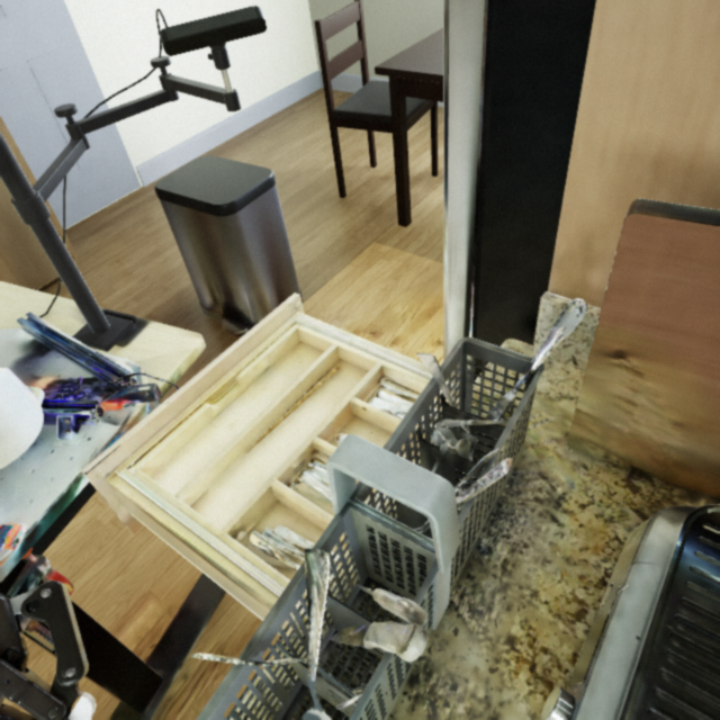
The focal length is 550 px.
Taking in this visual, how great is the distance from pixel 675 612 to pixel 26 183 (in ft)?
3.29

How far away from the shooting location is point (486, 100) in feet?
2.16

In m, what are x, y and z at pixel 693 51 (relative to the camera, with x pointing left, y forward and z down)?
(-0.289, 0.479, -0.268)

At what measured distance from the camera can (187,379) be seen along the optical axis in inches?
84.80

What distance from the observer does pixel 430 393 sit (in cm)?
57.6

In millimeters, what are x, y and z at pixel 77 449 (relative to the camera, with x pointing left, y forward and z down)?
(451, 880, 142)

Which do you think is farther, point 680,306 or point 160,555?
point 160,555

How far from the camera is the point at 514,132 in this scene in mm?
653

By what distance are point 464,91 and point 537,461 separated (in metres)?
0.45

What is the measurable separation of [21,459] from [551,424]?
0.80 m

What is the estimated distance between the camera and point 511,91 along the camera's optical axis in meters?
0.63

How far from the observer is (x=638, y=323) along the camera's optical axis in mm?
511

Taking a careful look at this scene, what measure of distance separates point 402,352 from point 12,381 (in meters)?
1.47

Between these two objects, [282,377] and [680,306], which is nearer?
[680,306]

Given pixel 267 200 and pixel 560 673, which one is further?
pixel 267 200

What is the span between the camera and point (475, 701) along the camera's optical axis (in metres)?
0.50

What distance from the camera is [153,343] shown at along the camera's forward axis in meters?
1.05
